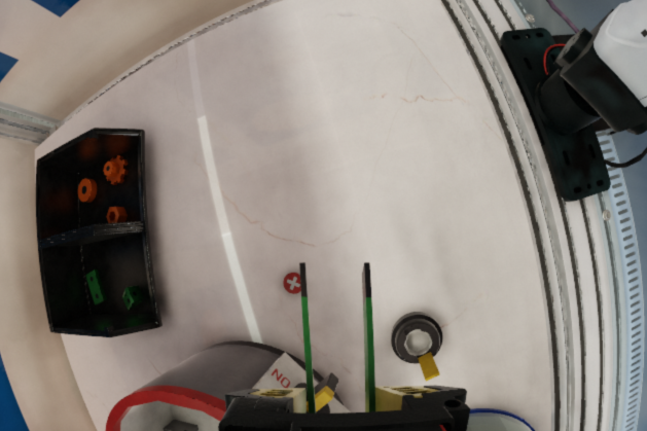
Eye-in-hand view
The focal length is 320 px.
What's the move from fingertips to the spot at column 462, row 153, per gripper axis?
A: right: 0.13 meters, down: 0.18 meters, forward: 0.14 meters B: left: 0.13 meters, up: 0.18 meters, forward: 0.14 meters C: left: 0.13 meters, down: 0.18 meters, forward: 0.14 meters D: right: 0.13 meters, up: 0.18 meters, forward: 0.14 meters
D: right: 0.13 meters, up: 0.18 meters, forward: 0.14 meters
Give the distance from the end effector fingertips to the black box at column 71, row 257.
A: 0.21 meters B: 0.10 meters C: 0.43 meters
C: 0.43 meters
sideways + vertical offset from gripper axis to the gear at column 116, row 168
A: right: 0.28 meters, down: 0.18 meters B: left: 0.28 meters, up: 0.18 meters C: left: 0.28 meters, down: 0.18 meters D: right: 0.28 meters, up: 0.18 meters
B: left: 0.28 meters, up: 0.18 meters
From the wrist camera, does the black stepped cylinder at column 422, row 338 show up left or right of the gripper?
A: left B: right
B: right
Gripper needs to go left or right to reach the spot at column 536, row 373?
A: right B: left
A: right
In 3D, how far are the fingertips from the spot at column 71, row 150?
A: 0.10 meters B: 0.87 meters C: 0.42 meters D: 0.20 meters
C: 0.42 meters
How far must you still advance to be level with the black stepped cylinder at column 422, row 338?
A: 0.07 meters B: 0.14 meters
B: 0.14 meters
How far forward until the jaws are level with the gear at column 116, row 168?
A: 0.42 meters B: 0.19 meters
B: 0.19 meters
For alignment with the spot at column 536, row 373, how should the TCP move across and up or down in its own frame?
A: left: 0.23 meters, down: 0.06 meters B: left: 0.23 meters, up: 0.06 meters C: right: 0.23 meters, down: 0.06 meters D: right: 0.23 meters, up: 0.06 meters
C: right: 0.23 meters, down: 0.06 meters
